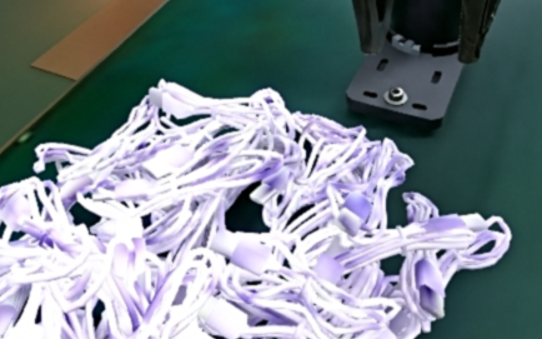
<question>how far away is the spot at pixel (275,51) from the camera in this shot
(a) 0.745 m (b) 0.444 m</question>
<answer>b</answer>
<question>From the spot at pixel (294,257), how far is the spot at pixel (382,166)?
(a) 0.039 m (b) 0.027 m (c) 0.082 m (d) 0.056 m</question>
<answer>c</answer>
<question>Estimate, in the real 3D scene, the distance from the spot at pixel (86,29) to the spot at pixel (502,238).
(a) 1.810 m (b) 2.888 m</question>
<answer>a</answer>
